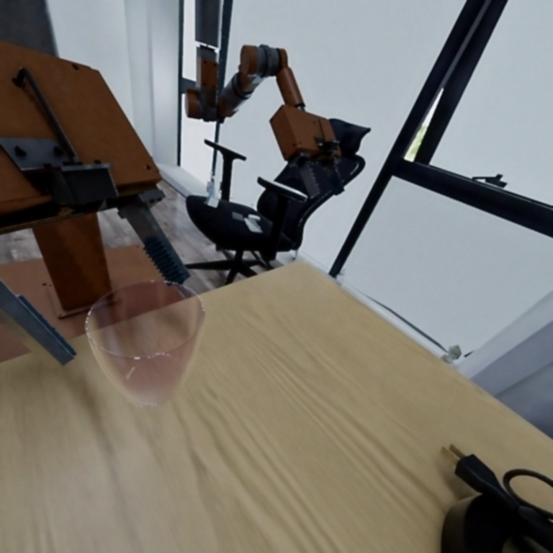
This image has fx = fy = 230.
How far back from the lens is the pink cup @ 165,335? Tell me briefly.
9.0 in or so.
From this vantage point, how far off is the table lamp @ 505,514? Tell me briefly.
Around 7.3 in.
Which is the far one, the point at 91,415 or the black office chair @ 280,214? Answer in a sentence.
The black office chair @ 280,214 is further away.
Find the distance between the point at 204,454 and the camera. Answer in a sentence.
The camera is 7.3 in from the point at 204,454.
Can you measure the table lamp @ 505,514 to the pink cup @ 165,335? Answer in a sentence.
I'd say 13.0 in.
Range to the point at 411,492? Tell me briefly.
Approximately 8.0 in.
